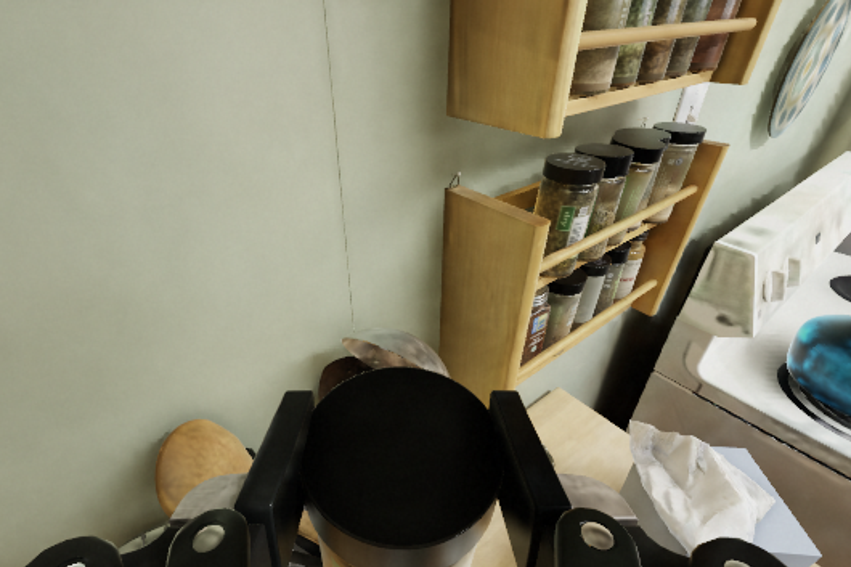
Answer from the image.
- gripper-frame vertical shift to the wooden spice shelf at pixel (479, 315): 8.4 centimeters down.
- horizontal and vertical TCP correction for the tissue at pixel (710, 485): 30.7 centimeters right, 25.0 centimeters down.
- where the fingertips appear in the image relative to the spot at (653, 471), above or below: Above.
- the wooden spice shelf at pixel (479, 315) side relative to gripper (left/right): Right.
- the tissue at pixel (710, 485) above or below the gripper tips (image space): Below.
